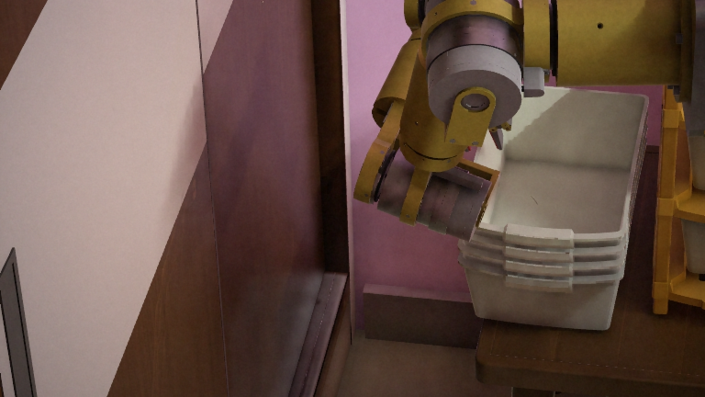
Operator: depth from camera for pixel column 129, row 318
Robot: I'd estimate 2.33 meters.
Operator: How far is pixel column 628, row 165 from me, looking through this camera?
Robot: It's 3.28 meters away.
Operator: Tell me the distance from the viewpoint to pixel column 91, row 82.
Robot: About 2.11 meters.
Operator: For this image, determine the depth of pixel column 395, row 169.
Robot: The depth is 2.59 meters.
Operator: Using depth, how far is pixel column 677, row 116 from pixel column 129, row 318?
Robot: 0.91 meters or so.
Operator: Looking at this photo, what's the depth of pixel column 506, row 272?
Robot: 3.04 meters.
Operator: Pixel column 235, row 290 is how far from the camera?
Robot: It's roughly 2.99 meters from the lens.
